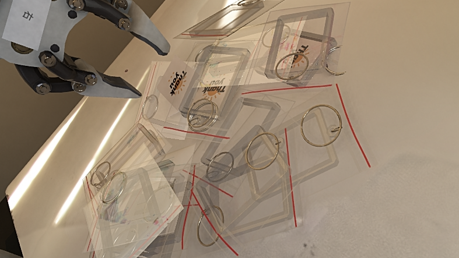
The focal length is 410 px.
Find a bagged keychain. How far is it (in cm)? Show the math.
Pixel: (228, 215)
Edge pixels: (205, 230), (296, 122)
Apparent size = sqrt((296 - 205)^2 + (230 - 122)^2) = 141 px
Physical size: about 8.9 cm
Depth = focal length * physical size / apparent size = 410 * 8.9 / 141 = 25.9 cm
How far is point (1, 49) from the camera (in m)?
0.26
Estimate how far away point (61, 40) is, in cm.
28.0
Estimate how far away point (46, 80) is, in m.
0.30
